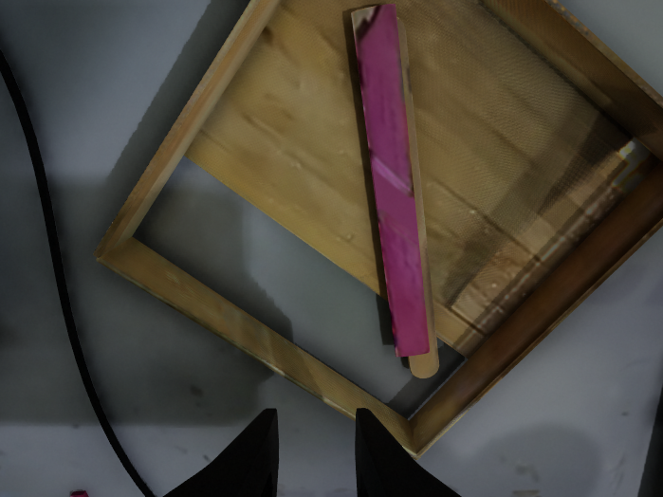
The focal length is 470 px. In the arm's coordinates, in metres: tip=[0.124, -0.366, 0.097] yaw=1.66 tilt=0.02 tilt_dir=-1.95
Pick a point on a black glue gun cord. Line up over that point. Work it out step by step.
Black glue gun cord: at (16, 92)
Spot straight below the gripper: (320, 349)
Error right in the picture ~ -0.078 m
Error up in the picture ~ 0.077 m
Picture right, in the arm's axes = (cos(yaw), sin(yaw)) = (cos(1.66), sin(1.66)) = (-0.089, 0.996)
Picture up, in the arm's axes = (-sin(yaw), cos(yaw)) = (-0.996, -0.089)
Move = error right * picture right + error up * picture up = -0.078 * (-0.089, 0.996) + 0.077 * (-0.996, -0.089) = (-0.070, -0.085) m
New position = tip + move = (0.124, -0.366) + (-0.070, -0.085) = (0.054, -0.451) m
Distance to move = sqrt((-0.070)**2 + (-0.085)**2) = 0.110 m
Lined up to begin with (within 0.02 m)? 0.110 >= 0.02, so no
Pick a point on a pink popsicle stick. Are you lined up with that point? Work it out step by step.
Pink popsicle stick: at (378, 45)
Spot straight below the gripper: (320, 349)
Error right in the picture ~ 0.015 m
Error up in the picture ~ 0.087 m
Picture right, in the arm's axes = (cos(yaw), sin(yaw)) = (cos(1.66), sin(1.66)) = (-0.089, 0.996)
Picture up, in the arm's axes = (-sin(yaw), cos(yaw)) = (-0.996, -0.089)
Move = error right * picture right + error up * picture up = 0.015 * (-0.089, 0.996) + 0.087 * (-0.996, -0.089) = (-0.088, 0.007) m
New position = tip + move = (0.124, -0.366) + (-0.088, 0.007) = (0.036, -0.359) m
Distance to move = sqrt((-0.088)**2 + 0.007**2) = 0.088 m
Lined up (within 0.02 m)? 0.088 >= 0.02, so no
